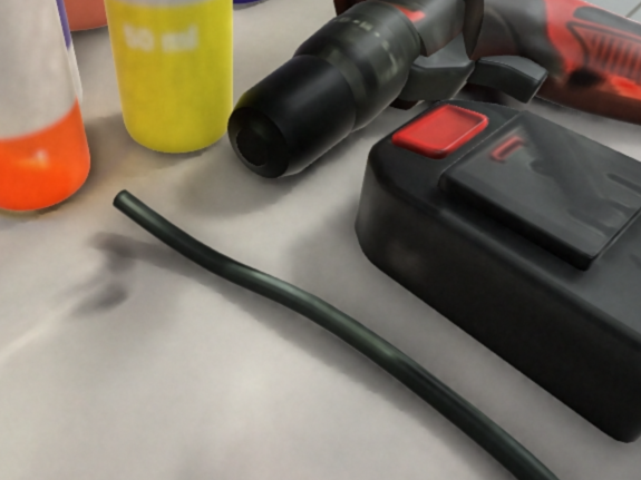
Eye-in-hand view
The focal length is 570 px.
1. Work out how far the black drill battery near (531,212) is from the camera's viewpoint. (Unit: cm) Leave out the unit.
17.3
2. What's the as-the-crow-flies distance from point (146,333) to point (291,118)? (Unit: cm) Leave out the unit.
9.3
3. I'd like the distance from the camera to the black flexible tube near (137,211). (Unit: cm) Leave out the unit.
19.6
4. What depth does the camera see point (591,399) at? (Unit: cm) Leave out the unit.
17.1
